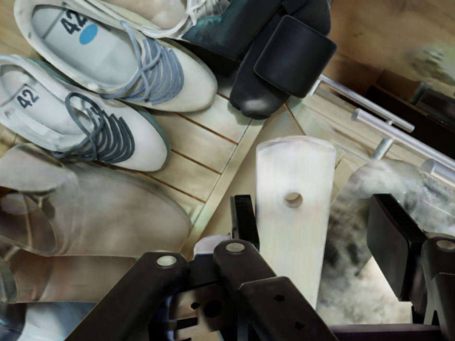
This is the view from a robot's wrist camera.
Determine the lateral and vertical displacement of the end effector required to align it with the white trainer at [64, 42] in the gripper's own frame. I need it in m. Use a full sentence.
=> To center the white trainer at [64, 42] on the tool axis, the gripper moves 0.210 meters left and 0.029 meters up.
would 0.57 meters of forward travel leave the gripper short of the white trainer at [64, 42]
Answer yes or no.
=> No.
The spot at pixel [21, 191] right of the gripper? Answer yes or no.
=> No.
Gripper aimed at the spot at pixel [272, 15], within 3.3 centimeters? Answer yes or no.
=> No.
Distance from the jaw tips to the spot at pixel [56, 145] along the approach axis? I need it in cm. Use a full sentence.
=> The forward distance from the fingertips along the gripper's axis to the spot at pixel [56, 145] is 35.1 centimeters.
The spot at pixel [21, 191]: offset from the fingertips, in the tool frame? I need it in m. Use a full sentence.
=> Measured from the fingertips in the end effector's frame, the spot at pixel [21, 191] lies 0.237 meters left, 0.106 meters down and 0.277 meters forward.
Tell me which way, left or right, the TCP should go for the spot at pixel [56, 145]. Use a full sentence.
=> Horizontally, the spot at pixel [56, 145] is offset from the gripper to the left.
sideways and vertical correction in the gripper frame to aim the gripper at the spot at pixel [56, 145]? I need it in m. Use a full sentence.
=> The in-plane displacement from the gripper axis to the spot at pixel [56, 145] amounts to 0.224 meters left and 0.081 meters down.
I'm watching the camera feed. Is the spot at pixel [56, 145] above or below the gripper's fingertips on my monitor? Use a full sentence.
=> In the image, the spot at pixel [56, 145] is above the gripper's fingertips.
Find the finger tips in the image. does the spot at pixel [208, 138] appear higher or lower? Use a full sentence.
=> In the image, the spot at pixel [208, 138] appears higher than the finger tips.
